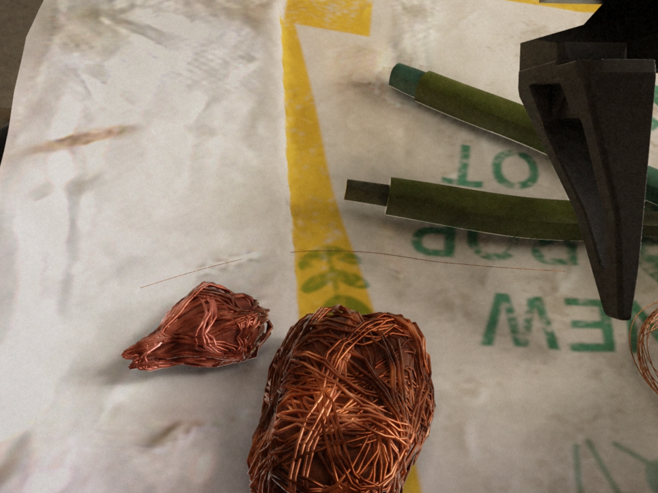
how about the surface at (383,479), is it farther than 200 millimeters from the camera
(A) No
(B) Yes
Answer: (B)
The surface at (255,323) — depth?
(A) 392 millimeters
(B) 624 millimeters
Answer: (A)
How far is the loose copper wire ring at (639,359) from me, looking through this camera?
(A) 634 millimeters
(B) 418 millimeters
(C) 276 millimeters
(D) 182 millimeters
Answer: (B)
